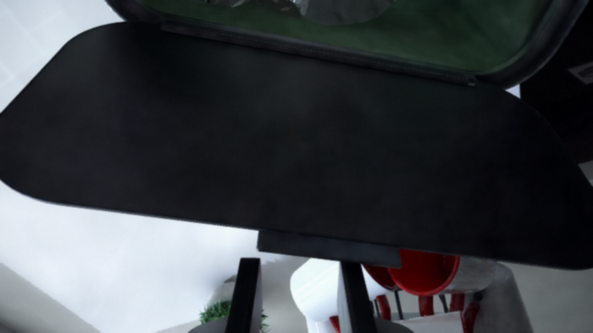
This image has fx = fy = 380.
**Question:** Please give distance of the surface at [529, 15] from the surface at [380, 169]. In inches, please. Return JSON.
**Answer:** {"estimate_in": 6.0}

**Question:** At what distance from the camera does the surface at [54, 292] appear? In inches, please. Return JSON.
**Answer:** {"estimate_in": 28.6}

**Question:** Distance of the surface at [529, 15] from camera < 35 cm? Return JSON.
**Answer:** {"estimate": true}

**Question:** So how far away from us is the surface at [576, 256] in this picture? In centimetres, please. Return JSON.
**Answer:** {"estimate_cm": 13.5}

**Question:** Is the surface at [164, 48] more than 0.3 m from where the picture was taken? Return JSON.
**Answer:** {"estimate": false}

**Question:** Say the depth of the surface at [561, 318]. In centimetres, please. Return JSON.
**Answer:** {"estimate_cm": 77.0}

